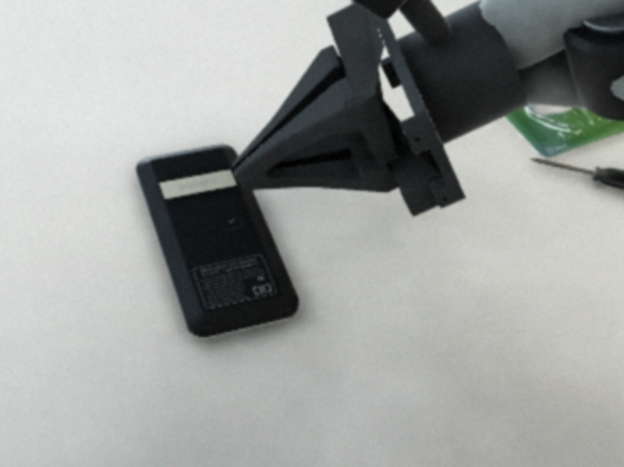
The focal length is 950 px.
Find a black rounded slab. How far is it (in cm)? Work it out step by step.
Location: (218, 280)
Edge pixels: (162, 255), (266, 221)
Span in pixels = sqrt((266 - 162)^2 + (255 - 221)^2) = 109 px
Real span ≈ 6.0 cm
Distance from the camera = focal length * real span / span in pixels = 950 * 6.0 / 109 = 52.3 cm
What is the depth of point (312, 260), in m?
0.511
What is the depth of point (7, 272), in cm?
49.0
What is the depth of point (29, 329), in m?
0.468
